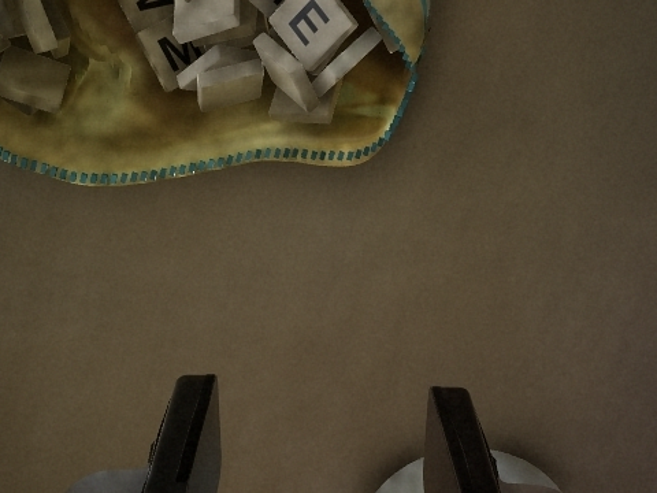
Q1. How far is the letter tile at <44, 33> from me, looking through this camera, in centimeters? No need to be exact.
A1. 23 centimeters

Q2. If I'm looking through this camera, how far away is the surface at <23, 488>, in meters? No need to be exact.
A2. 0.31 meters

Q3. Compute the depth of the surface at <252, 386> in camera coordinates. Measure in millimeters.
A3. 298 millimeters

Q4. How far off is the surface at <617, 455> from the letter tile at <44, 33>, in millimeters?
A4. 240 millimeters

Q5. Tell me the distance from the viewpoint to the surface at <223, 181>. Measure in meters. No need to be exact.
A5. 0.27 meters

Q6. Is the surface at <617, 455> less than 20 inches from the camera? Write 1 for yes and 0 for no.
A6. 1

